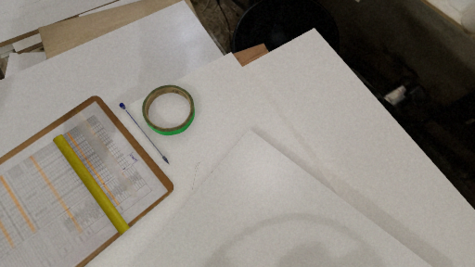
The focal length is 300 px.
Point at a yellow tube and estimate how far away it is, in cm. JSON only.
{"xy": [71, 155], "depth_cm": 49.6}
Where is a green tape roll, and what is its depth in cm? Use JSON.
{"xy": [182, 93], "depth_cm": 54.1}
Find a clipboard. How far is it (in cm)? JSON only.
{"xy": [29, 231], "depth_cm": 45.7}
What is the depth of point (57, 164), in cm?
49.4
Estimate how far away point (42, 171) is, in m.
0.488
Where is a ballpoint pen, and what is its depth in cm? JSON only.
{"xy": [131, 118], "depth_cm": 52.5}
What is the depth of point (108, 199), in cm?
47.7
